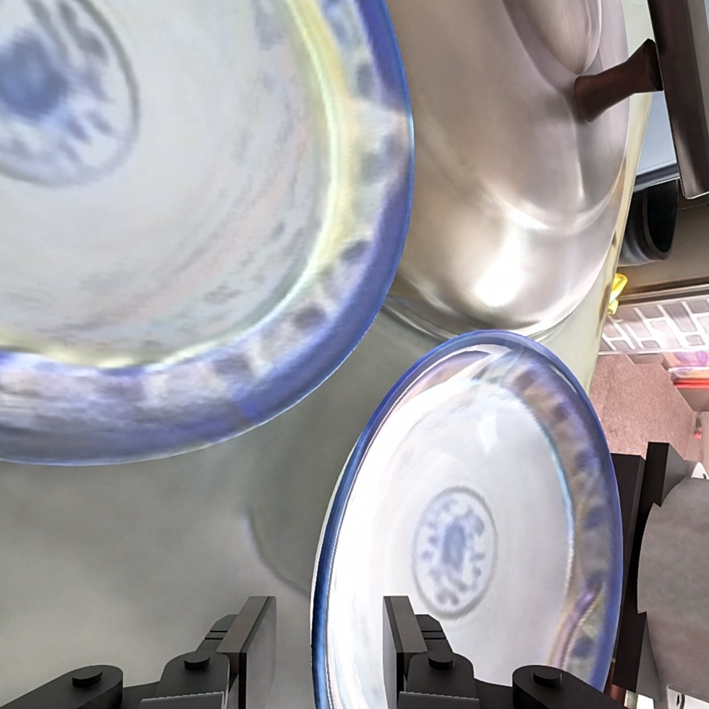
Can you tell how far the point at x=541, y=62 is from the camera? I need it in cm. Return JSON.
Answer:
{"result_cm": 23.5}
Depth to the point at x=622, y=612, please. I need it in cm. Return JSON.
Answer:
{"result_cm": 35.9}
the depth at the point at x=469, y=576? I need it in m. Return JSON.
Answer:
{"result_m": 0.233}
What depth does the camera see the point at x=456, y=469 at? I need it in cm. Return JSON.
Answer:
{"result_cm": 23.1}
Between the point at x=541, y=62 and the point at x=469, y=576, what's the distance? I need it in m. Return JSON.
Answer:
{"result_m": 0.230}
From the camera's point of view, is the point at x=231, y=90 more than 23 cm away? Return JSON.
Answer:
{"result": false}
